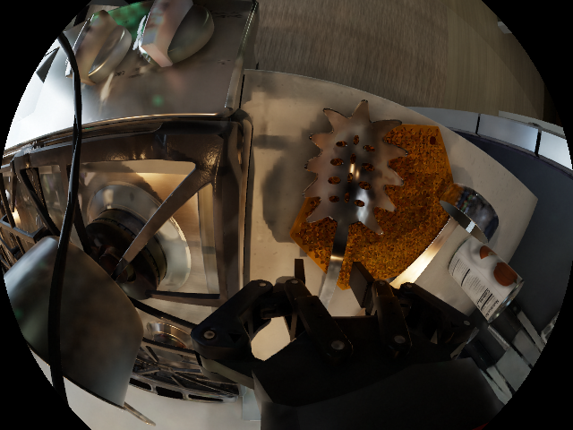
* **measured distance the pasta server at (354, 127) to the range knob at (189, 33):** 12.1cm
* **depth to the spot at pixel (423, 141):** 13.6cm
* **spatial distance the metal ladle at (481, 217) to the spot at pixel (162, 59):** 24.7cm
